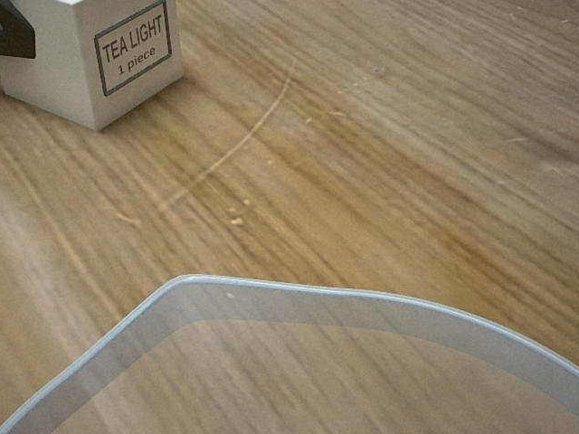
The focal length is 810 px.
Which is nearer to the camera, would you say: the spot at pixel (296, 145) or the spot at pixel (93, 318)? The spot at pixel (93, 318)
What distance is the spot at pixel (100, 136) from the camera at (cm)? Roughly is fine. 30 centimetres
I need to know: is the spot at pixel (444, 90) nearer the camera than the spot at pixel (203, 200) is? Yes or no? No
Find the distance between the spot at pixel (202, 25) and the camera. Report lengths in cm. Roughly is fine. 37 centimetres
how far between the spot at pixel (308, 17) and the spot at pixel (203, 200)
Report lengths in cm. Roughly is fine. 14 centimetres
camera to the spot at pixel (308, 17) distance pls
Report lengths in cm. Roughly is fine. 38 centimetres
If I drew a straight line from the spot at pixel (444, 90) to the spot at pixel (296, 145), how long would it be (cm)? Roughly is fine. 7 centimetres
